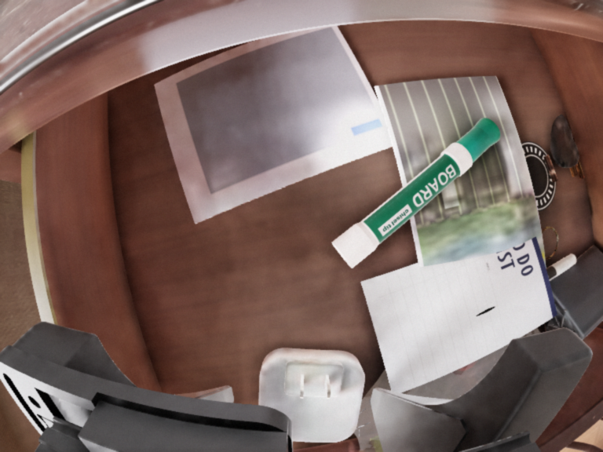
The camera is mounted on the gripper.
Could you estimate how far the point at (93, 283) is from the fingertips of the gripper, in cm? 12.7 cm.
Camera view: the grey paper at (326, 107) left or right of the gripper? Right.
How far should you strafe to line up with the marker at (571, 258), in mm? 197 mm right.
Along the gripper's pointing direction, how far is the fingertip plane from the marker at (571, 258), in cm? 3.7 cm.
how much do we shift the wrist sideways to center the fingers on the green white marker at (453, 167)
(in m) 0.082 m right.
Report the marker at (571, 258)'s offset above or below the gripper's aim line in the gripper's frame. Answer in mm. 57 mm up.
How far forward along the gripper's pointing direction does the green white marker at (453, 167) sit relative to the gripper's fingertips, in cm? 4.6 cm.
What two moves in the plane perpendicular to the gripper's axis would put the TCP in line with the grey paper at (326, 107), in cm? 1.3 cm right, 14.3 cm up.
